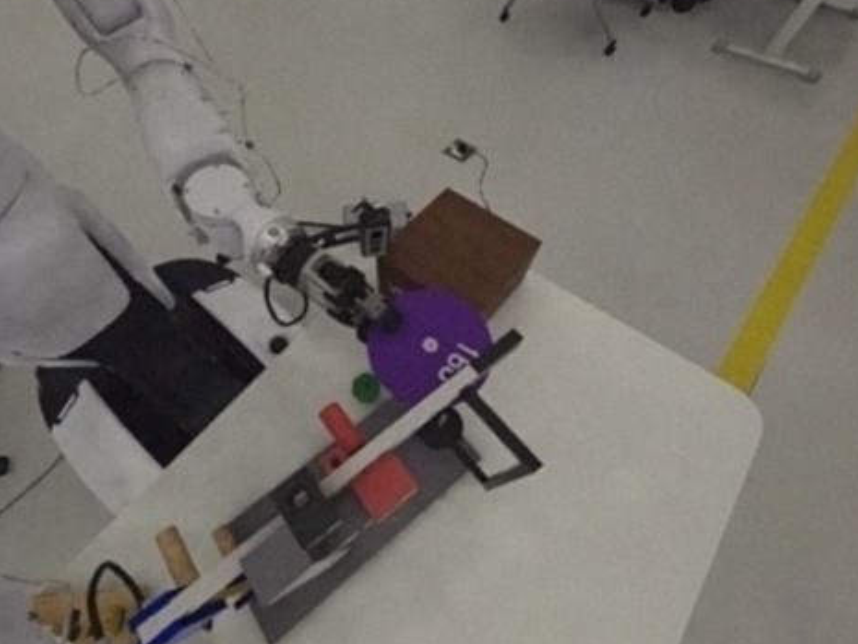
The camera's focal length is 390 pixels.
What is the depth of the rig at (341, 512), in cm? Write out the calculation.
Real size ≈ 13.8 cm
Edge pixels: (307, 461), (370, 556)
Apparent size = sqrt((370 - 307)^2 + (556 - 461)^2) = 114 px
Depth = focal length * real size / apparent size = 390 * 13.8 / 114 = 47.2 cm
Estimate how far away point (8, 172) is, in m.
0.406
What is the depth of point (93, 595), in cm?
28.5
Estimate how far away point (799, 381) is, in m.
1.236
